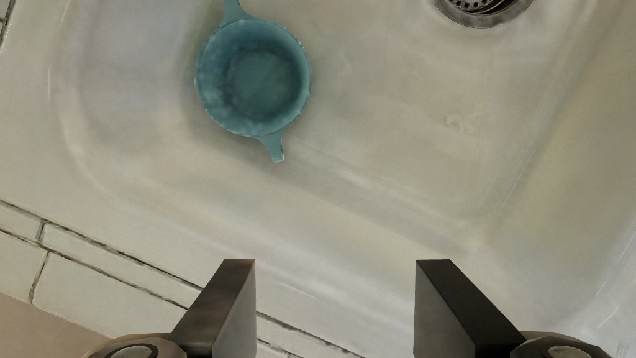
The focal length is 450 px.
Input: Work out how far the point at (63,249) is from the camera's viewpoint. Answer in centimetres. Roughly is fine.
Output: The distance from the camera to the point at (63,249) comes out to 26 centimetres.
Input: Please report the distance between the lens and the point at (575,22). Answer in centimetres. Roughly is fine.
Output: The camera depth at the point at (575,22) is 42 centimetres.
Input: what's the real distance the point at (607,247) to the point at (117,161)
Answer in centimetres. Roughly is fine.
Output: distance from the point at (607,247) to the point at (117,161) is roughly 33 centimetres
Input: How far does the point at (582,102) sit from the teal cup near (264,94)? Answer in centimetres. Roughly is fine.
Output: A string stretched from the teal cup near (264,94) to the point at (582,102) would measure 29 centimetres.
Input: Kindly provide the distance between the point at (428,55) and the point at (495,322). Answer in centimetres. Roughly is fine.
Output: Taking depth into account, the point at (428,55) and the point at (495,322) are 40 centimetres apart.
